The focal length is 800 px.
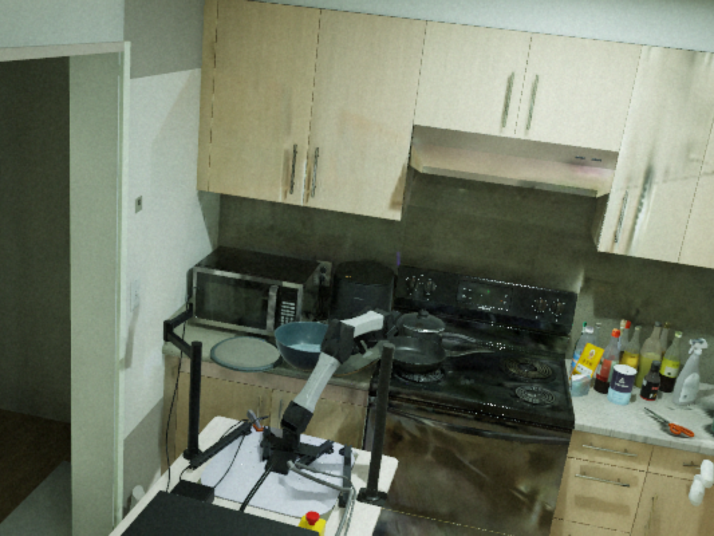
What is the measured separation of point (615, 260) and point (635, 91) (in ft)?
2.555

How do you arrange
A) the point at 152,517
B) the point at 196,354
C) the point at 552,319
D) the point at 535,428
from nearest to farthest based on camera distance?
the point at 152,517 < the point at 196,354 < the point at 535,428 < the point at 552,319

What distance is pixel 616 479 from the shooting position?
10.028 ft

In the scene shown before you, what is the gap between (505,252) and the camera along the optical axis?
136.19 inches

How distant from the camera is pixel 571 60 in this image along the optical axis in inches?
114.40

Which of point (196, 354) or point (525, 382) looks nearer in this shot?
point (196, 354)

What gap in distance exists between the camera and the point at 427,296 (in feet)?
11.263

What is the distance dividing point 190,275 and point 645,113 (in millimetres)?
1922

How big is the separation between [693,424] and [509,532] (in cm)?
81.8

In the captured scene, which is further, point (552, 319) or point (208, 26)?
point (552, 319)

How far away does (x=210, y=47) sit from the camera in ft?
10.250

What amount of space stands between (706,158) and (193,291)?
206.9 centimetres

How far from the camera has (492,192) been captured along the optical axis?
11.136 feet

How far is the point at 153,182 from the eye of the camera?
2.857 m

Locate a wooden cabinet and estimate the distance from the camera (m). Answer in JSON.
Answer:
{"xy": [371, 122], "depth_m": 3.098}

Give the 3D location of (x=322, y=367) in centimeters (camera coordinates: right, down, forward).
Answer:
(-11.8, 33.8, 269.4)

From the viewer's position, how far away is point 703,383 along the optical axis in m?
3.457

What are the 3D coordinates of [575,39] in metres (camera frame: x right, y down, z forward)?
(0.785, -0.821, 2.882)
